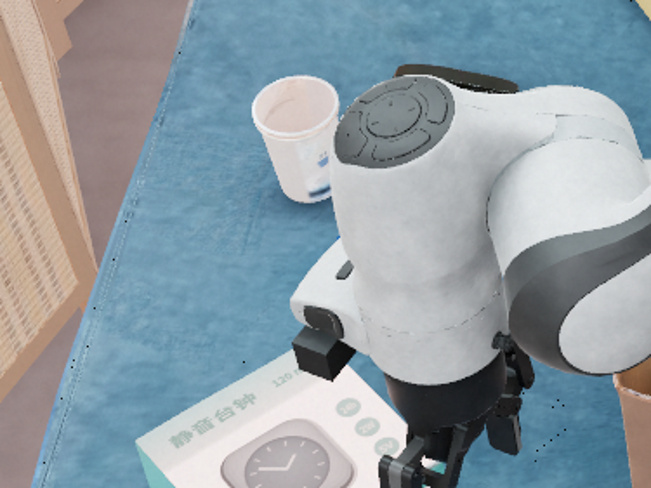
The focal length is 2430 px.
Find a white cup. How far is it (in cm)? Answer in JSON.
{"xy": [318, 98], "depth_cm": 209.5}
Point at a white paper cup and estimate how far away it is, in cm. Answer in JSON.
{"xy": [301, 162], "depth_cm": 207.2}
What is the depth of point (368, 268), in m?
1.378
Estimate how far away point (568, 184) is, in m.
1.331
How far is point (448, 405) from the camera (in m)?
1.470
